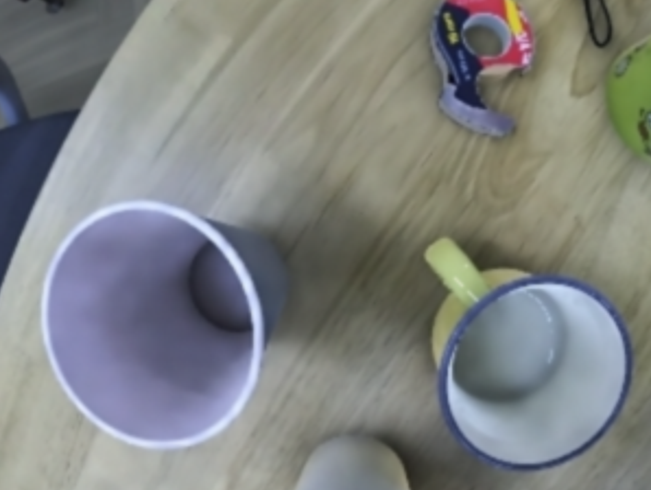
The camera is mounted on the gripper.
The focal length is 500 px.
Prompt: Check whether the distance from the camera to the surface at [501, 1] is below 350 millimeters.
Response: Yes.

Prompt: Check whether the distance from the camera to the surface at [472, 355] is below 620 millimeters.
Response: Yes.

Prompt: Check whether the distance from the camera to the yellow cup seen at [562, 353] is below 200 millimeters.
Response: No.

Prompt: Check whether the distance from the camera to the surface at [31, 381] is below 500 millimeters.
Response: Yes.

